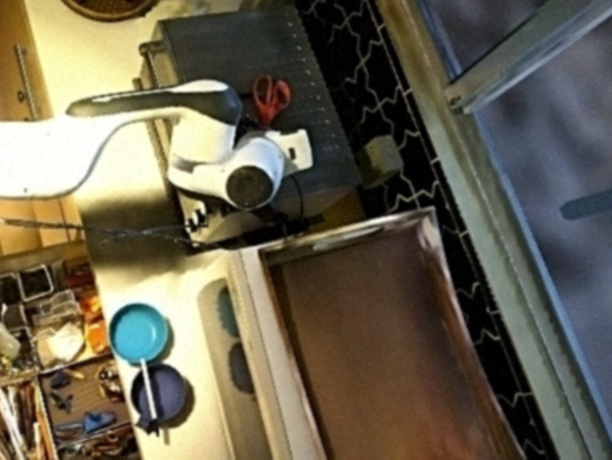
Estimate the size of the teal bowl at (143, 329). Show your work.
Physical size ~ 11.7 cm
Opposite edges: (106, 332), (167, 332)
Apparent size = 167 - 106 = 61 px
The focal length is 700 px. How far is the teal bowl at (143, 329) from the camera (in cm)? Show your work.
Depth = focal length * physical size / apparent size = 700 * 11.7 / 61 = 134.3 cm
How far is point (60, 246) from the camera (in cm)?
147.6
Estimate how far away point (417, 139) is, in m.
1.424
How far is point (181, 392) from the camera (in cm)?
136.5
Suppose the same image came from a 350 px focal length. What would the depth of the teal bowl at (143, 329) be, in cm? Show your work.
Depth = focal length * physical size / apparent size = 350 * 11.7 / 61 = 67.1 cm
